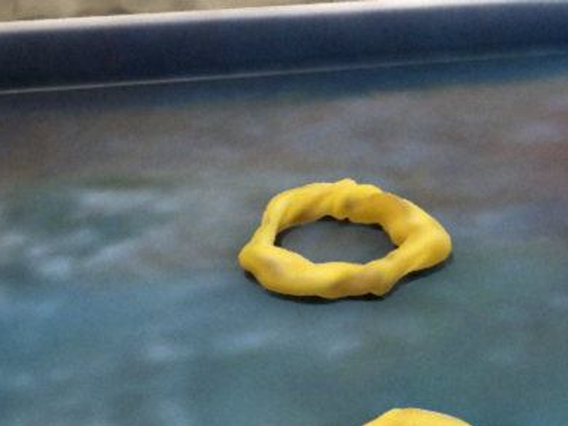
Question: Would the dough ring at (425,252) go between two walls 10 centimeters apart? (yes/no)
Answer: Yes

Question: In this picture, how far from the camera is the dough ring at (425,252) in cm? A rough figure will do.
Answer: About 28 centimeters

